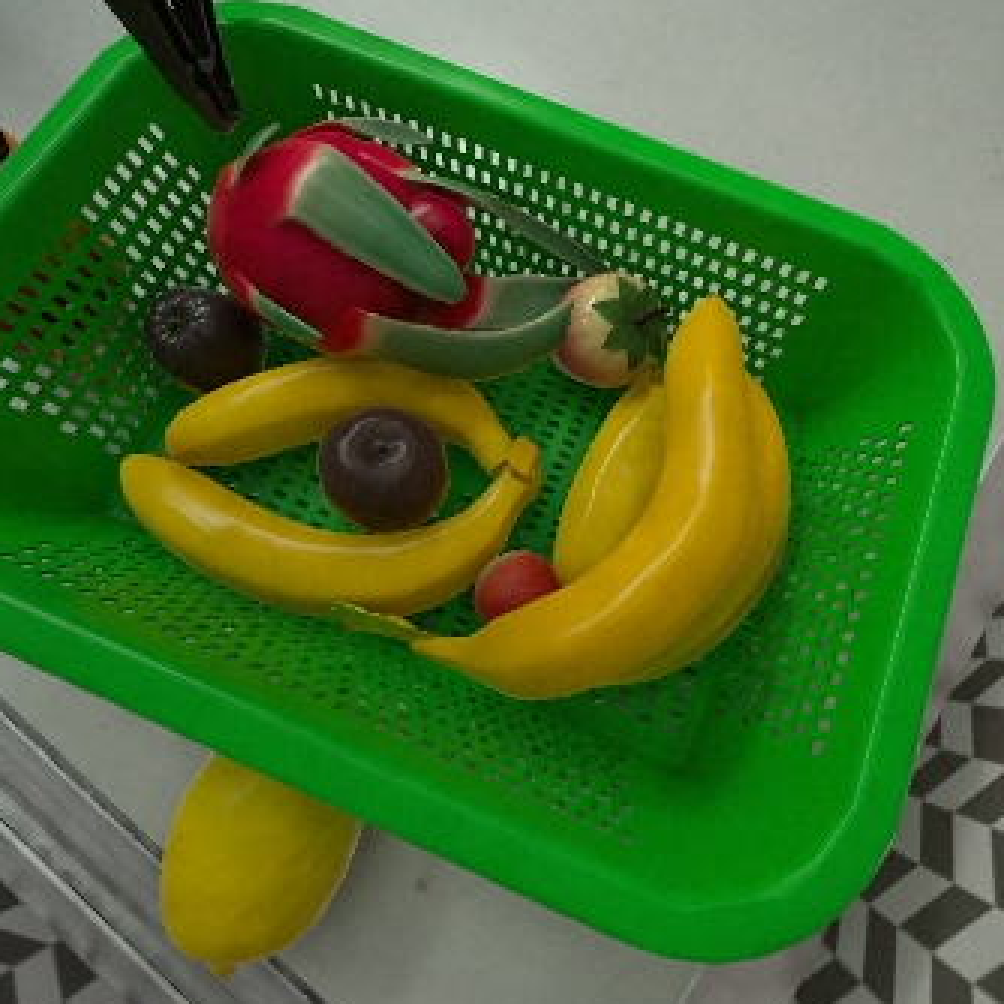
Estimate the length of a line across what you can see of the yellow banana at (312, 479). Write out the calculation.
True span ≈ 15.8 cm
Endpoints: (165, 440), (507, 531)
Span in pixels = √((507 - 165)² + (531 - 440)²) = 354 px
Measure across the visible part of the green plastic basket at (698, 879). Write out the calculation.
True span ≈ 25.8 cm
Endpoints: (276, 780), (587, 114)
Span in pixels = √((587 - 276)² + (780 - 114)²) = 735 px
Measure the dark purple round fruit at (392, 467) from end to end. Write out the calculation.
True span ≈ 5.0 cm
Endpoints: (319, 480), (444, 459)
Span in pixels = √((444 - 319)² + (480 - 459)²) = 127 px
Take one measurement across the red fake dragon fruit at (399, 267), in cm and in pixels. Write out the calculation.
True span ≈ 14.1 cm
Endpoints: (241, 156), (534, 363)
Span in pixels = √((534 - 241)² + (363 - 156)²) = 359 px
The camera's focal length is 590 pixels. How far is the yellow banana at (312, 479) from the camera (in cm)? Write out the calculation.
Depth = focal length · true span / span in pixels = 590 · 15.8 / 354 = 26.3 cm
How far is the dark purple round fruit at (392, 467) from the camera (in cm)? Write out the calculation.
Depth = focal length · true span / span in pixels = 590 · 5.0 / 127 = 23.2 cm
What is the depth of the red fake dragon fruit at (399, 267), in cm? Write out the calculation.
Depth = focal length · true span / span in pixels = 590 · 14.1 / 359 = 23.2 cm
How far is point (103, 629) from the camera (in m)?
0.18
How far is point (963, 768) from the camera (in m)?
0.25
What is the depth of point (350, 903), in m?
0.25
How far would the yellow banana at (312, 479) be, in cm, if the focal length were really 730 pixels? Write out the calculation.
Depth = focal length · true span / span in pixels = 730 · 15.8 / 354 = 32.6 cm
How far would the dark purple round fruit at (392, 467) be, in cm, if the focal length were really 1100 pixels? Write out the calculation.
Depth = focal length · true span / span in pixels = 1100 · 5.0 / 127 = 43.3 cm
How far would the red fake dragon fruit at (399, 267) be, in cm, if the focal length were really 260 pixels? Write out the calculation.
Depth = focal length · true span / span in pixels = 260 · 14.1 / 359 = 10.2 cm
